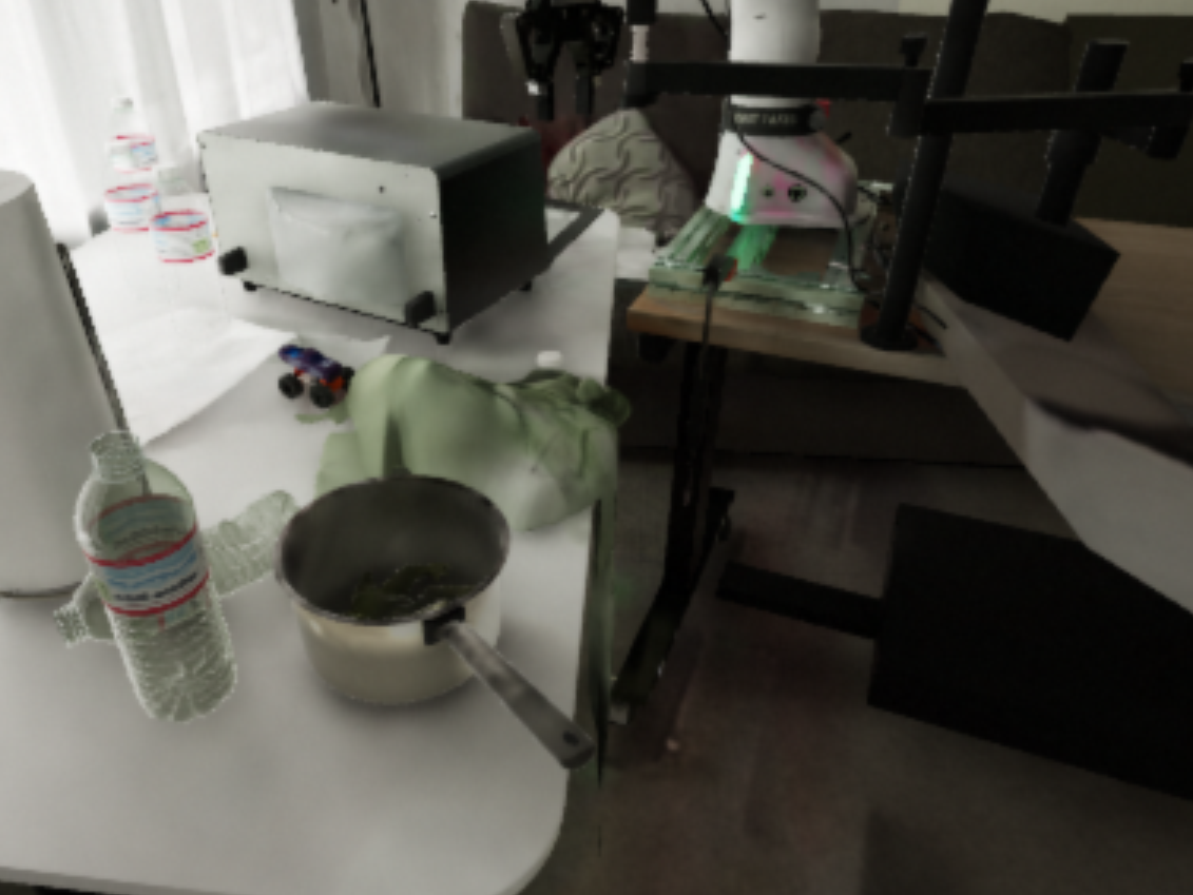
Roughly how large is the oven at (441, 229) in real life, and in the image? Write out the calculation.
True span ≈ 45.9 cm
Opposite edges: (209, 200), (569, 246)
Span in the image = √((569 - 209)² + (246 - 200)²) = 363 px
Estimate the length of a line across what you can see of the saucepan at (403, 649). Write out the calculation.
True span ≈ 12.1 cm
Opposite edges: (323, 681), (499, 612)
Span in the image = √((499 - 323)² + (681 - 612)²) = 189 px
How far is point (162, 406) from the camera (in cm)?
86.5
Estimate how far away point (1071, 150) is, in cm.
81.3
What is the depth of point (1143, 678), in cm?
125.2
